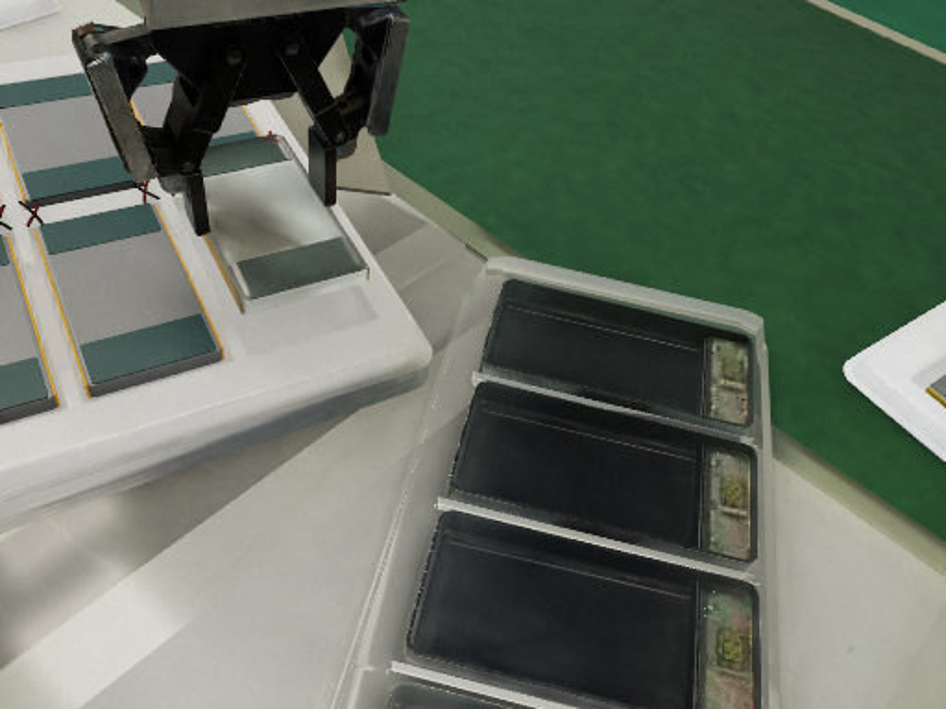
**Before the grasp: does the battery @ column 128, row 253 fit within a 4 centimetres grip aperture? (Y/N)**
N

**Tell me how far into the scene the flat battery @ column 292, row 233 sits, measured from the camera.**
43.9 centimetres

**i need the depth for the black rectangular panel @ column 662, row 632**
38.0 centimetres

